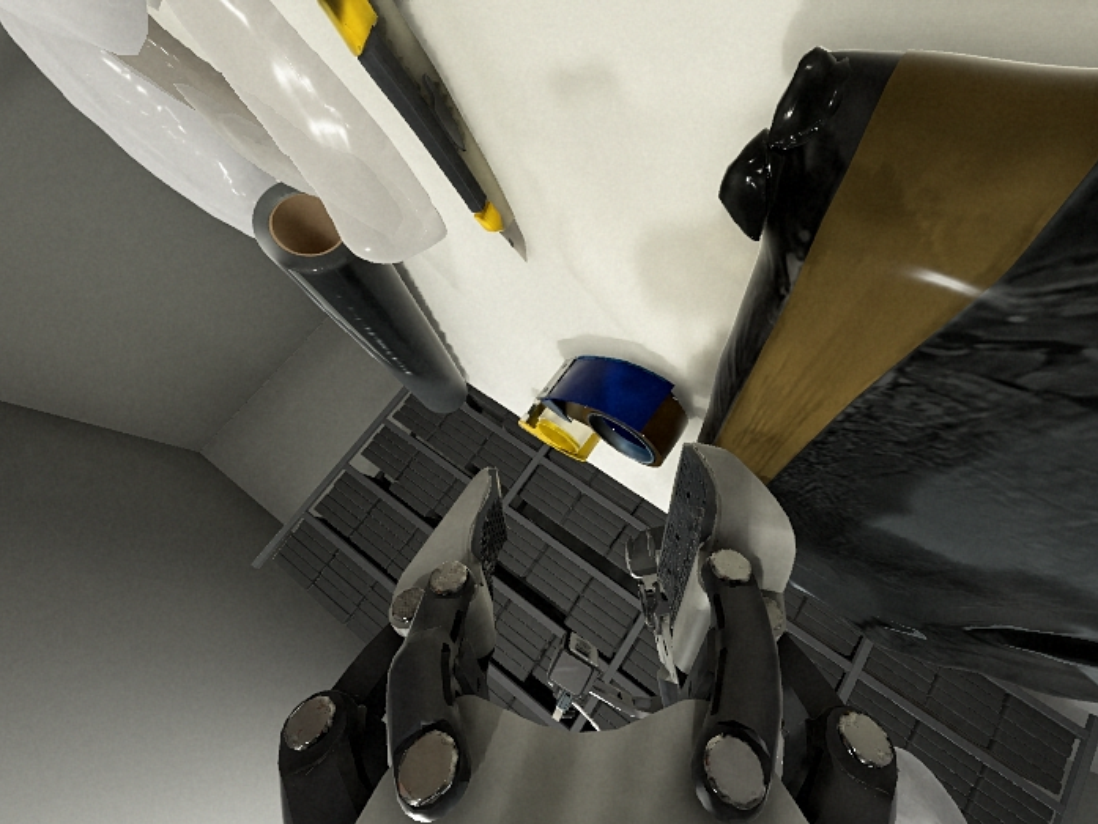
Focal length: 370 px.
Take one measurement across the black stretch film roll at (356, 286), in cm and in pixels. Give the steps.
Real size ≈ 46.9 cm
Opposite edges: (261, 197), (467, 390)
Size in pixels = √((467 - 261)² + (390 - 197)²) = 282 px
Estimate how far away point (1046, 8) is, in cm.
8.5
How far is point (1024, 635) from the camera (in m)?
0.21
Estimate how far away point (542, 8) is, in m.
0.14
